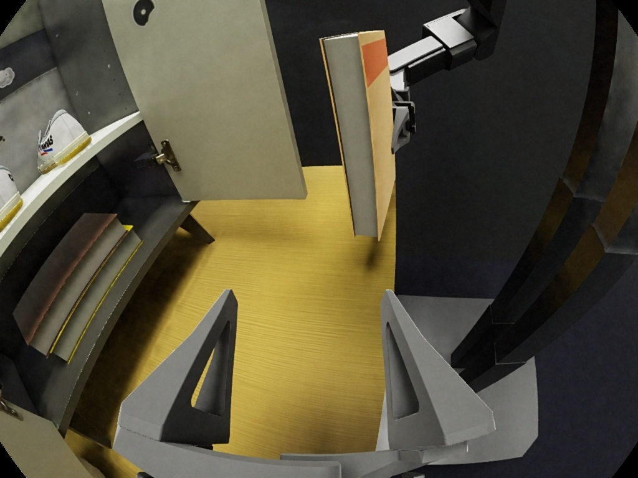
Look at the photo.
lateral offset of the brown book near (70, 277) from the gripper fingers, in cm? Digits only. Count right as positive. -36.1
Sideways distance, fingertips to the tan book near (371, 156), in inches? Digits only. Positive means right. 2.5
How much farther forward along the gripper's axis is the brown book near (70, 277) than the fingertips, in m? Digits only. 0.072
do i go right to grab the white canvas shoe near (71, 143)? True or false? False
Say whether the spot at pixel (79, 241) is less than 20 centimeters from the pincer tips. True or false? False
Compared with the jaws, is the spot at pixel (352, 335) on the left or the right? right
